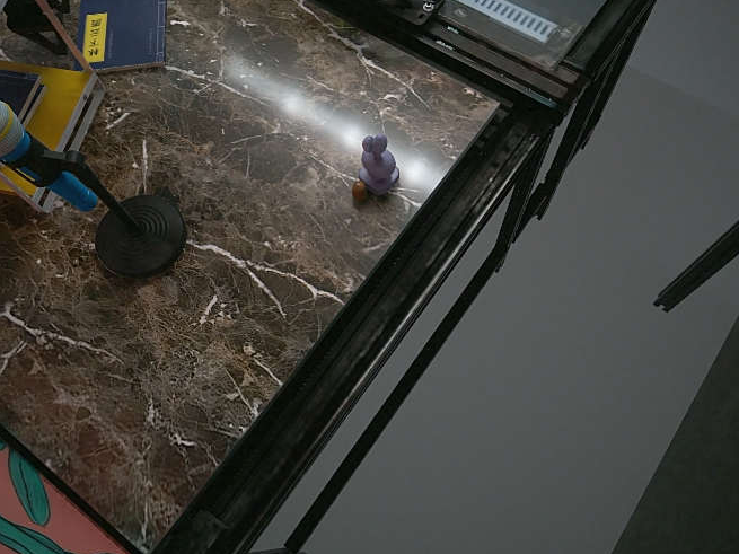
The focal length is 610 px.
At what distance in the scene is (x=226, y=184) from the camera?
0.798 meters

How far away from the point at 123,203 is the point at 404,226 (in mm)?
359

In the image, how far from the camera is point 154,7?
0.914 metres

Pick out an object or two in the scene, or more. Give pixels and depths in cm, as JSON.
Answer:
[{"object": "dark blue book", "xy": [108, 10], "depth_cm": 91.5}, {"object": "black microphone stand", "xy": [155, 228], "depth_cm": 75.3}, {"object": "small purple toy", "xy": [375, 166], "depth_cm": 73.9}, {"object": "blue microphone", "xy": [0, 128], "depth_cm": 54.2}]

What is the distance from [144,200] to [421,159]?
1.179 feet

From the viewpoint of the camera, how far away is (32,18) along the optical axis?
799 mm

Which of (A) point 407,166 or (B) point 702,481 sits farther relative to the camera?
(A) point 407,166

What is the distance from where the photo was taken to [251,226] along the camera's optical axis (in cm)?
77.2

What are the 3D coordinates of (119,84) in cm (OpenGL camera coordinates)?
(-35.8, 27.5, -87.1)

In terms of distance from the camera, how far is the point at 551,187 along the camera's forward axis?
1.460 m

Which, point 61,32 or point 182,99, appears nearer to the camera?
point 61,32

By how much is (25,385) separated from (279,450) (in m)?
0.304

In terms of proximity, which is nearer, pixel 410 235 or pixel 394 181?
pixel 394 181

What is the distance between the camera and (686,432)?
0.683 m

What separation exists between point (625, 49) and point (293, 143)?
0.917 metres

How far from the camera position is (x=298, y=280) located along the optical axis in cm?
74.1

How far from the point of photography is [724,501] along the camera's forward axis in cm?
49.6

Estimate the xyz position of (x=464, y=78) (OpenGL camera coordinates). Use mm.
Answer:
(135, 284, -874)
